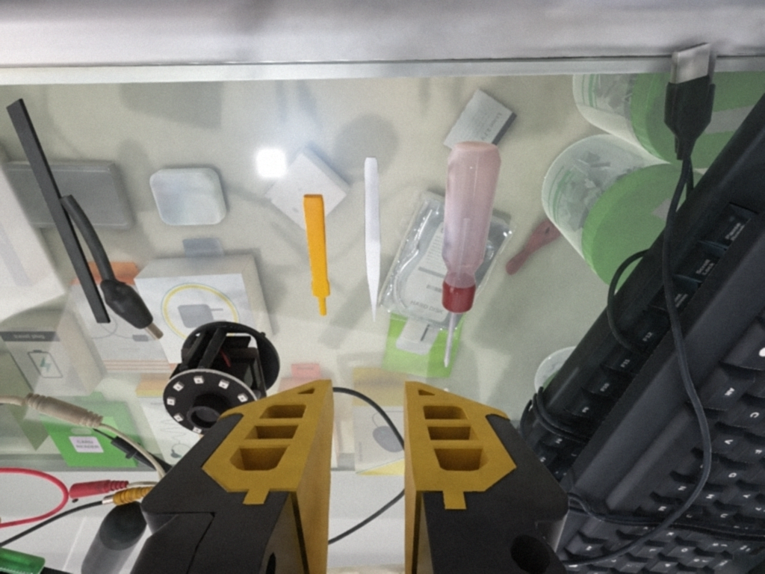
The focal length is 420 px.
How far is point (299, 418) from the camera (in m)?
0.105
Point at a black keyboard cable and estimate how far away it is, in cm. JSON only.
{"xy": [681, 184], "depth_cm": 18.5}
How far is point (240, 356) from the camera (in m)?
0.234
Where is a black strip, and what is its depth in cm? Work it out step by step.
Location: (79, 258)
Endpoints: (13, 102), (102, 323)
Size in the image = sqrt((102 - 13)^2 + (323 - 102)^2) = 238 px
Real size ≈ 11.5 cm
Depth = focal length * real size / size in the image = 420 * 11.5 / 238 = 20.3 cm
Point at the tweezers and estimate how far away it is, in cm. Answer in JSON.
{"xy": [371, 169], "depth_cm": 19.4}
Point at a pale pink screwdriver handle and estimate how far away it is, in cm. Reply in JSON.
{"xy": [467, 157], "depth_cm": 17.5}
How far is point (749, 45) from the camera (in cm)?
17.1
